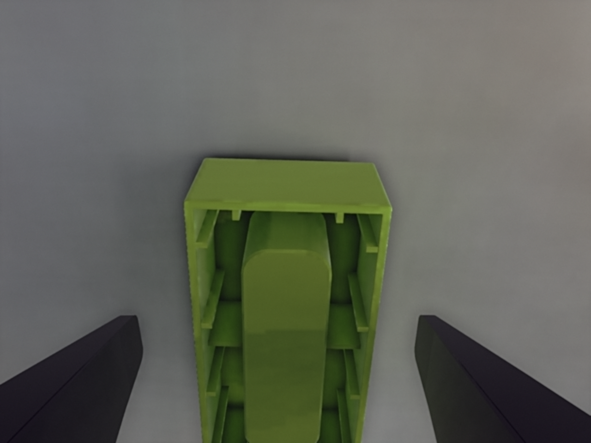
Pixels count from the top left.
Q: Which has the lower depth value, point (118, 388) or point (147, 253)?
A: Going with point (118, 388).
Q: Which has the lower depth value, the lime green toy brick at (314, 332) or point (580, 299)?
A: Going with the lime green toy brick at (314, 332).
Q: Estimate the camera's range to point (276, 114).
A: Close to 9.4cm.
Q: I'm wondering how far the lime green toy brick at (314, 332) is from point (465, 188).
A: It's about 4.3cm.
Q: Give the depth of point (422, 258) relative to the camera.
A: 10.8cm or so.
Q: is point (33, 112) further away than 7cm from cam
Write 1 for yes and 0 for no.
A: 1
